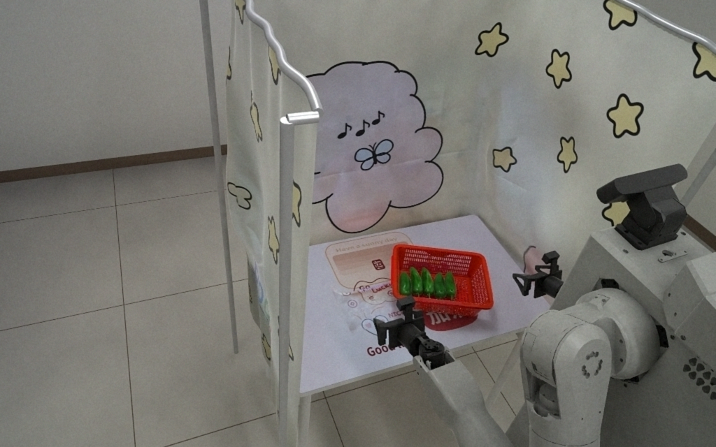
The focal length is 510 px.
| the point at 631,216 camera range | 0.91 m |
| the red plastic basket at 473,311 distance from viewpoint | 1.77 m |
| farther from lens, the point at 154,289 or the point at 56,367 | the point at 154,289 |
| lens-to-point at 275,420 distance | 2.22 m |
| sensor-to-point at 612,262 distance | 0.89 m |
